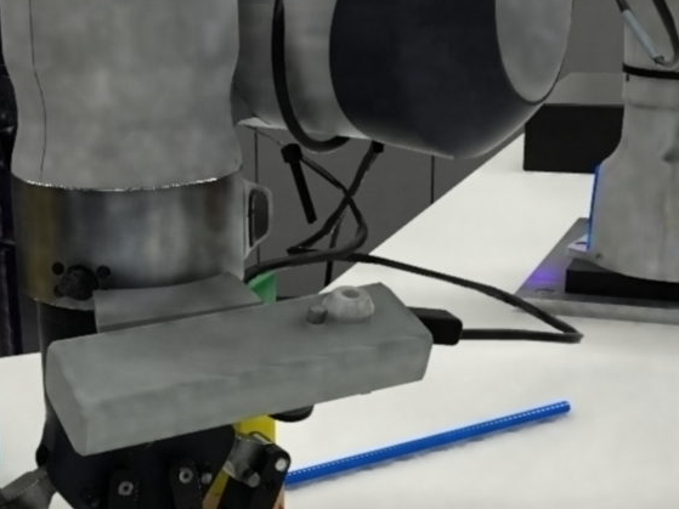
Relative to the camera, point <479, 323> is deeper than the blue stick at <521, 418> by 23.9 cm.
Point <620, 461> is at a depth of 82.5 cm.
Measured from the camera, point <245, 30> is 51.8 cm away.
Point <35, 27> lies at roughly 46.3 cm from the camera.
Measured from the camera, point <94, 0> is 45.5 cm away.
